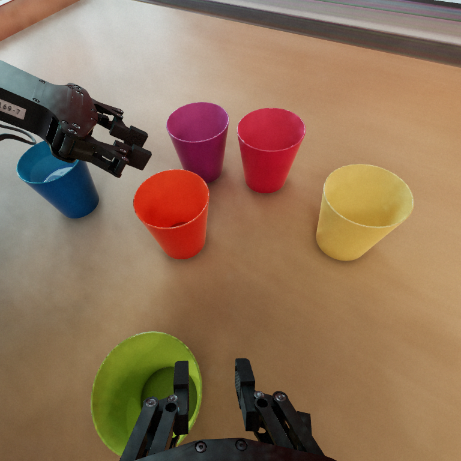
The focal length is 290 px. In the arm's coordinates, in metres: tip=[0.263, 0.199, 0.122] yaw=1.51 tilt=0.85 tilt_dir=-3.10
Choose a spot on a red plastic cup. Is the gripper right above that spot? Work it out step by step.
Red plastic cup: pixel (176, 228)
Spot straight below the gripper: (220, 392)
Offset right in the picture ≈ -0.027 m
Offset up in the picture ≈ 0.126 m
Picture right, in the arm's axes = (cos(yaw), sin(yaw)) = (cos(1.51), sin(1.51)) = (0.061, 0.998)
Picture up, in the arm's axes = (-sin(yaw), cos(yaw)) = (-0.998, 0.061)
Move = offset right * picture right + offset up * picture up = -0.027 * (0.061, 0.998) + 0.126 * (-0.998, 0.061) = (-0.127, -0.019) m
Goal = tip + move = (0.263, 0.199) + (-0.127, -0.019) = (0.136, 0.180) m
Distance to move = sqrt((-0.127)^2 + (-0.019)^2) = 0.128 m
Lined up (within 0.02 m)? 0.128 >= 0.02, so no
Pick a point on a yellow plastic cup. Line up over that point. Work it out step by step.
Yellow plastic cup: pixel (343, 234)
Spot straight below the gripper: (220, 392)
Offset right in the picture ≈ 0.125 m
Offset up in the picture ≈ 0.118 m
Picture right, in the arm's axes = (cos(yaw), sin(yaw)) = (cos(1.51), sin(1.51)) = (0.061, 0.998)
Picture up, in the arm's axes = (-sin(yaw), cos(yaw)) = (-0.998, 0.061)
Move = offset right * picture right + offset up * picture up = 0.125 * (0.061, 0.998) + 0.118 * (-0.998, 0.061) = (-0.110, 0.132) m
Goal = tip + move = (0.263, 0.199) + (-0.110, 0.132) = (0.153, 0.331) m
Distance to move = sqrt((-0.110)^2 + 0.132^2) = 0.172 m
Lined up already (within 0.02 m)? 0.172 >= 0.02, so no
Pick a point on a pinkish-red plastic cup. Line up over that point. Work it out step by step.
Pinkish-red plastic cup: pixel (280, 134)
Spot straight below the gripper: (220, 392)
Offset right in the picture ≈ 0.098 m
Offset up in the picture ≈ 0.273 m
Picture right, in the arm's axes = (cos(yaw), sin(yaw)) = (cos(1.51), sin(1.51)) = (0.061, 0.998)
Picture up, in the arm's axes = (-sin(yaw), cos(yaw)) = (-0.998, 0.061)
Move = offset right * picture right + offset up * picture up = 0.098 * (0.061, 0.998) + 0.273 * (-0.998, 0.061) = (-0.266, 0.114) m
Goal = tip + move = (0.263, 0.199) + (-0.266, 0.114) = (-0.003, 0.313) m
Distance to move = sqrt((-0.266)^2 + 0.114^2) = 0.289 m
Lined up already (within 0.02 m)? 0.289 >= 0.02, so no
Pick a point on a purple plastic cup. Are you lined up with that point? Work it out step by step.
Purple plastic cup: pixel (196, 139)
Spot straight below the gripper: (220, 392)
Offset right in the picture ≈ -0.008 m
Offset up in the picture ≈ 0.304 m
Picture right, in the arm's axes = (cos(yaw), sin(yaw)) = (cos(1.51), sin(1.51)) = (0.061, 0.998)
Picture up, in the arm's axes = (-sin(yaw), cos(yaw)) = (-0.998, 0.061)
Move = offset right * picture right + offset up * picture up = -0.008 * (0.061, 0.998) + 0.304 * (-0.998, 0.061) = (-0.304, 0.011) m
Goal = tip + move = (0.263, 0.199) + (-0.304, 0.011) = (-0.041, 0.210) m
Distance to move = sqrt((-0.304)^2 + 0.011^2) = 0.304 m
Lined up (within 0.02 m)? 0.304 >= 0.02, so no
